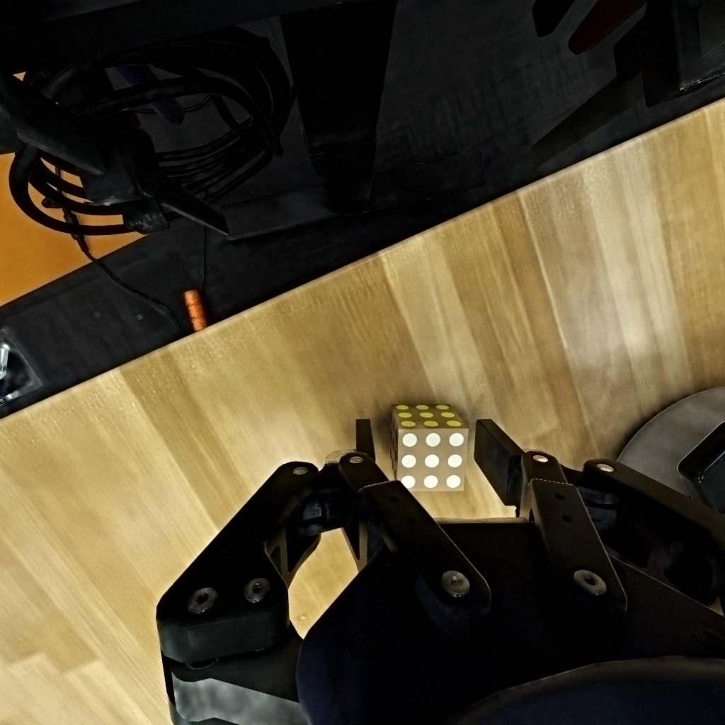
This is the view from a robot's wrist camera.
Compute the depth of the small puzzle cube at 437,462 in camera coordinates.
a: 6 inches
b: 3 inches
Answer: a
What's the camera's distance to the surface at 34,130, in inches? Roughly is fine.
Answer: 4 inches.
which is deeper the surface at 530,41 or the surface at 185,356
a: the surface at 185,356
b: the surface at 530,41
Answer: b
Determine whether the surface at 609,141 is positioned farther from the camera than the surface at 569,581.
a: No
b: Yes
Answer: b
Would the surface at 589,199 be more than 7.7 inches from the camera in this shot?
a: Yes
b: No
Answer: b
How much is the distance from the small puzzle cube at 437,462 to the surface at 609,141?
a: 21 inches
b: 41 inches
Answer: b
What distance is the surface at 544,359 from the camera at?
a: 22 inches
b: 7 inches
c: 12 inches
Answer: b
